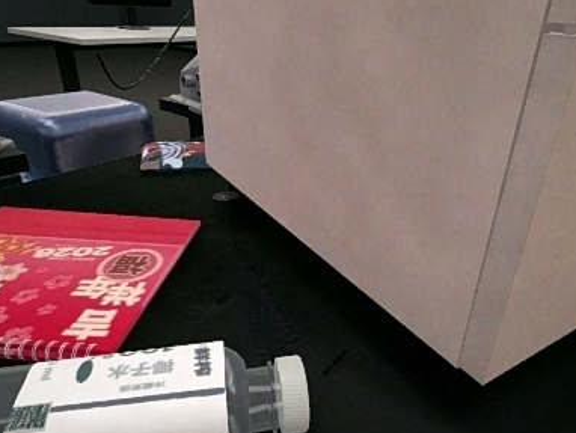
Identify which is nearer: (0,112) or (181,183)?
(181,183)

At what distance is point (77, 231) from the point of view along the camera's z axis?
17.60 inches

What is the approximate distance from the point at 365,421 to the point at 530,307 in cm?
11.3

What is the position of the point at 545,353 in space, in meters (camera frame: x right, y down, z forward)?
(0.184, 0.098, 0.294)

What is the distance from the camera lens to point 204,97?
0.48 meters

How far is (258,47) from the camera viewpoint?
0.35m

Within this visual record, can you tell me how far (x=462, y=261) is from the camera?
0.21m

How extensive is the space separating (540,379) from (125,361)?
0.25 metres

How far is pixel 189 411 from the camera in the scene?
0.646 ft

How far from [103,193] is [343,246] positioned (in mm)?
355

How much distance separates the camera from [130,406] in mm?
197

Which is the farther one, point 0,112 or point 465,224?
point 0,112

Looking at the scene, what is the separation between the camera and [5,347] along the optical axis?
0.29 metres

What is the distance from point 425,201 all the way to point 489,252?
0.141 feet

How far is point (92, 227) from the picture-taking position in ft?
1.50

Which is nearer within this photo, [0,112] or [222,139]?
[222,139]

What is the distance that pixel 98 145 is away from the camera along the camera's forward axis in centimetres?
79.3

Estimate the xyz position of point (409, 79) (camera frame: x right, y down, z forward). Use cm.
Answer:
(6.0, -6.7, 21.6)

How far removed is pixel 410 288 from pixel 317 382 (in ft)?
0.29

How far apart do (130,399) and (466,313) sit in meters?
0.16

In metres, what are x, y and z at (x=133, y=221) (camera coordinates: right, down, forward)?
(-0.155, 0.006, 0.469)

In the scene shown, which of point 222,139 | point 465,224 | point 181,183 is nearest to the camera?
point 465,224

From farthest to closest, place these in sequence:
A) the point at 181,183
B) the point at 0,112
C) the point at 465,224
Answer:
the point at 0,112 → the point at 181,183 → the point at 465,224
